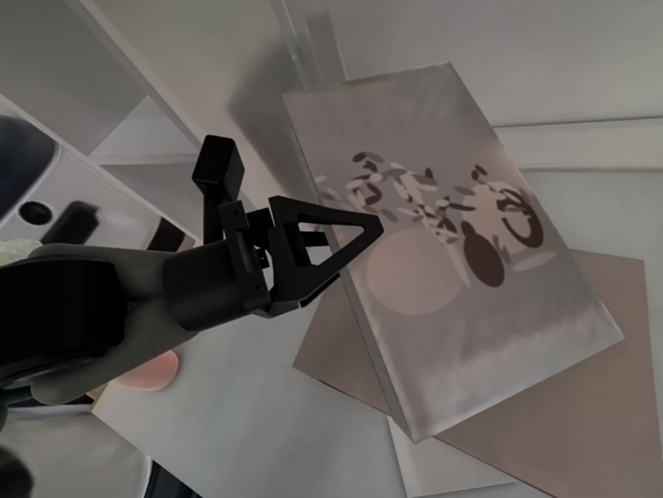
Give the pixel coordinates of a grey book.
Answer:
(439, 318)

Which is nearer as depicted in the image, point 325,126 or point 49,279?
point 49,279

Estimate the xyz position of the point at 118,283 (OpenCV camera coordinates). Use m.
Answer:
(-0.125, 0.020, 0.151)

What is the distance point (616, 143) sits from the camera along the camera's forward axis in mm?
352

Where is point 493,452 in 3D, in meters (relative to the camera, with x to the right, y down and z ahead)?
(0.143, 0.179, 0.226)

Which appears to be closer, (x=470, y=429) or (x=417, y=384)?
(x=417, y=384)

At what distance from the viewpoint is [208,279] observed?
0.16 m

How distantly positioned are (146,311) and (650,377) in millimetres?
398

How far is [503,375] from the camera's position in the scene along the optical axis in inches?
6.34

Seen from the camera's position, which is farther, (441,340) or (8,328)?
(441,340)

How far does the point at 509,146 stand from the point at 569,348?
0.35 m

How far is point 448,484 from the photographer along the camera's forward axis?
265 millimetres

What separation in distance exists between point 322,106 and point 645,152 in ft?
1.50

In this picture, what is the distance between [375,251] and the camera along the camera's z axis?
0.587 feet

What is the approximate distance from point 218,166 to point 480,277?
0.667ft

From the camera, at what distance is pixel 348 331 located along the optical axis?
317 mm

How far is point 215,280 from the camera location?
0.16m

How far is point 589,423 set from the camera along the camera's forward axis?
217 mm
